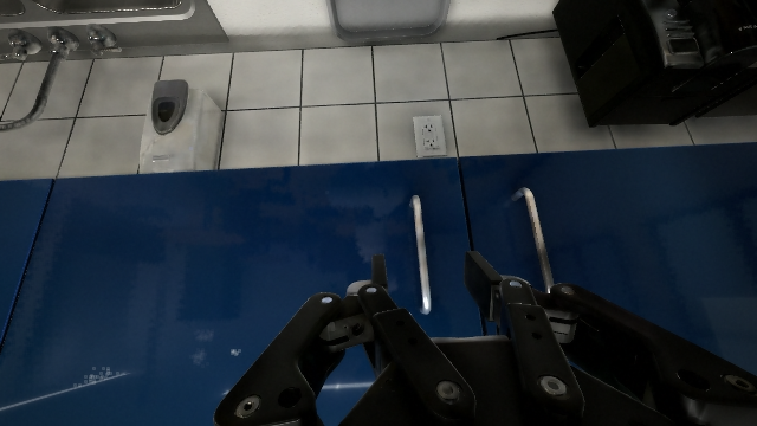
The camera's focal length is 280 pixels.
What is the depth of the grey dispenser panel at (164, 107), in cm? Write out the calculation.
Physical size ≈ 7.6 cm
Edge pixels: (151, 107), (186, 107)
Size in the image = 186 − 151 = 35 px
Depth = focal length × physical size / size in the image = 280 × 7.6 / 35 = 60.8 cm
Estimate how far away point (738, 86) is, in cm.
53.9
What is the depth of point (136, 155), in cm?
72.5
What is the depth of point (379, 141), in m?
0.730
